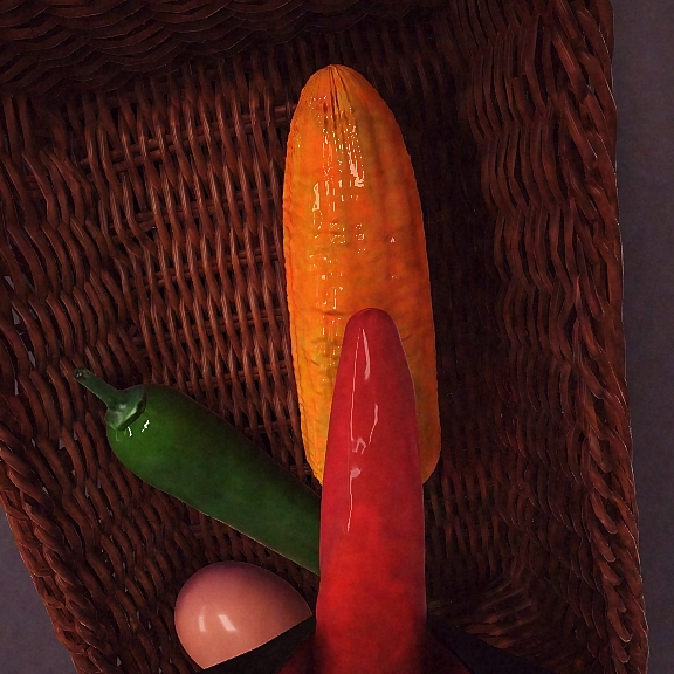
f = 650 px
So is the green chili pepper left of the fingers, or right of them?

left

Would the green chili pepper remain out ahead of the end effector after it moves 2 cm forward? Return a boolean.

True

